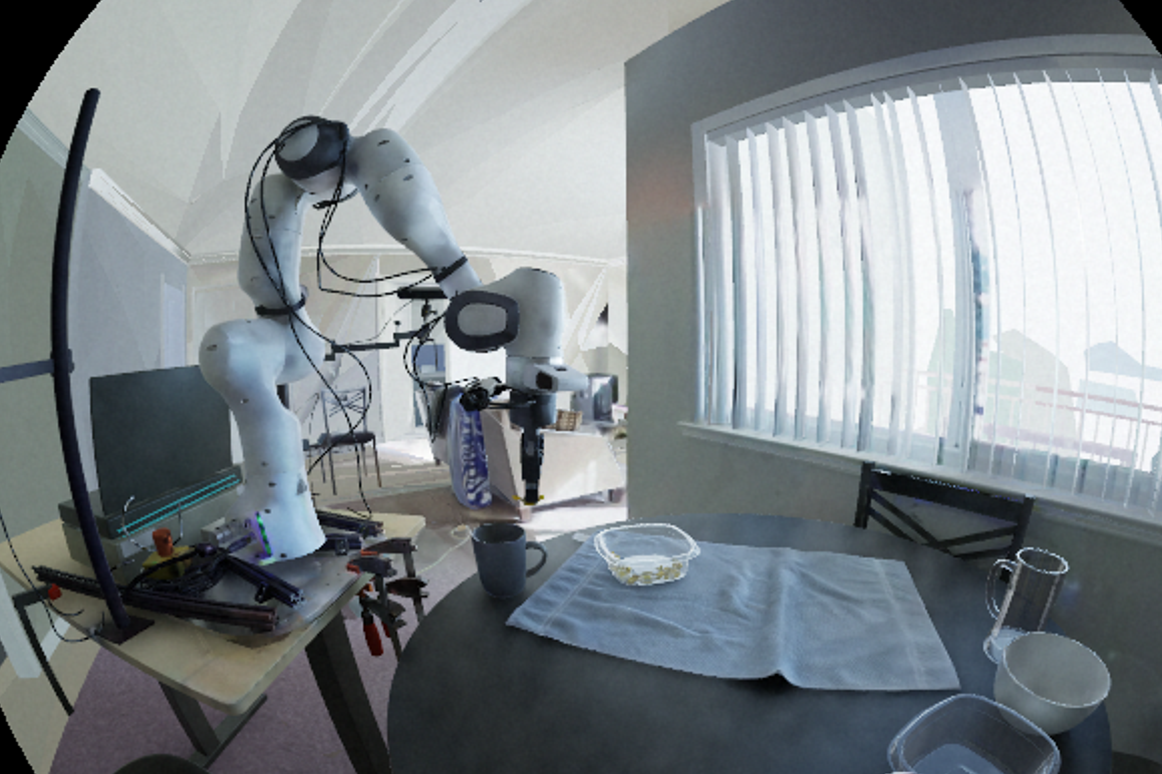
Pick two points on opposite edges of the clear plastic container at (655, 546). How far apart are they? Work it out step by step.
Physical span ~ 16.7 cm
Edges: (604, 558), (700, 549)
Span in the image = sqrt((700 - 604)**2 + (558 - 549)**2) = 96 px
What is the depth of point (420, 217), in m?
0.588
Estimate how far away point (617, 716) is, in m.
0.454
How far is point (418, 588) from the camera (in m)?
0.776
